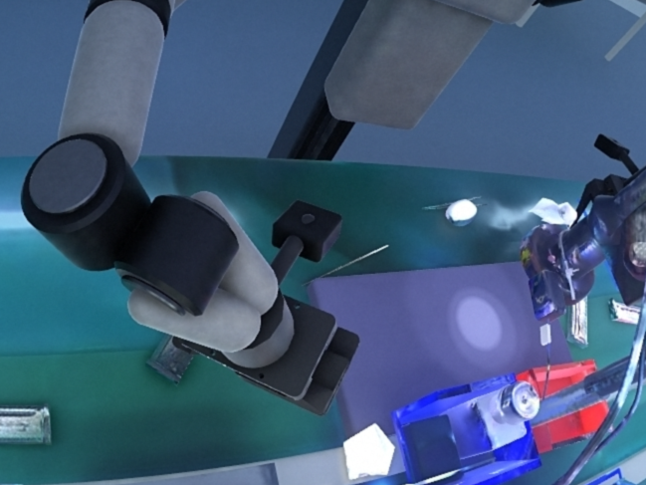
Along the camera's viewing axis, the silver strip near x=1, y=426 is 417 mm out.
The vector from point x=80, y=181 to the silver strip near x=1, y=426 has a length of 327 mm.
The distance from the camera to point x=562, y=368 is 620 mm.
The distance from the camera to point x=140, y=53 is 308 mm.
